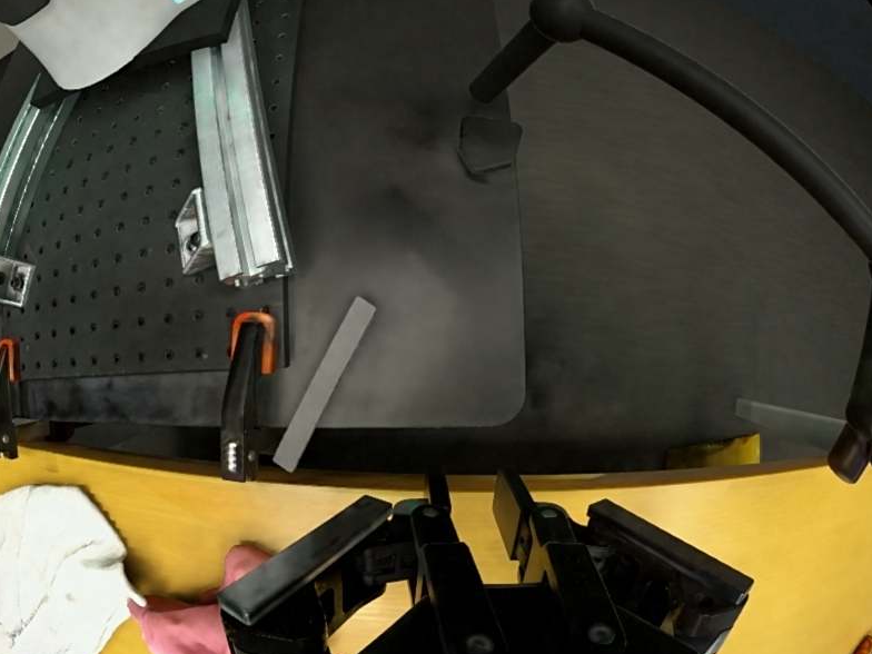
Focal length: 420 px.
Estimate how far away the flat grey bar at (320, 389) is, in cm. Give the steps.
Real size ≈ 12.3 cm
Endpoints: (281, 466), (366, 301)
Size in the image = sqrt((366 - 281)^2 + (466 - 301)^2) = 186 px
Distance from the camera = focal length * real size / size in the image = 420 * 12.3 / 186 = 27.8 cm
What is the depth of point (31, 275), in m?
0.254
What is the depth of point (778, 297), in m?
0.959
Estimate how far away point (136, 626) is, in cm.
29.8
